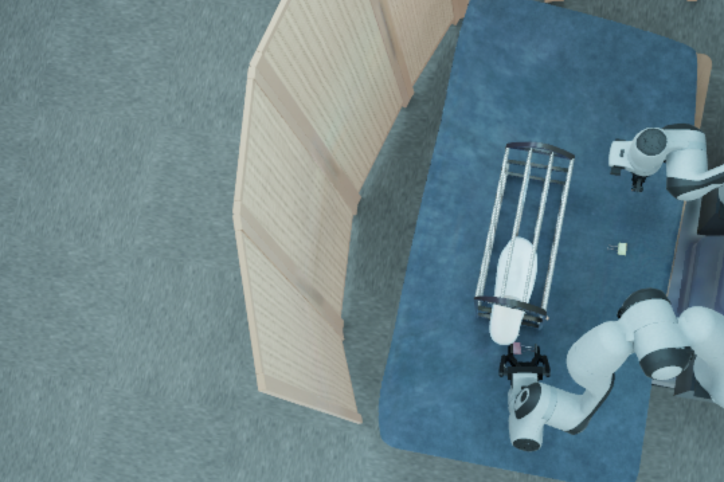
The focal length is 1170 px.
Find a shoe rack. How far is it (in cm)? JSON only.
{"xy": [524, 308], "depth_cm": 289.9}
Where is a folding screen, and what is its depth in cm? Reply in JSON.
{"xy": [308, 144], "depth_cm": 323.1}
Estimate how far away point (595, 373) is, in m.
2.72
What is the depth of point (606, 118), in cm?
335.7
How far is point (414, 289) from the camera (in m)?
3.37
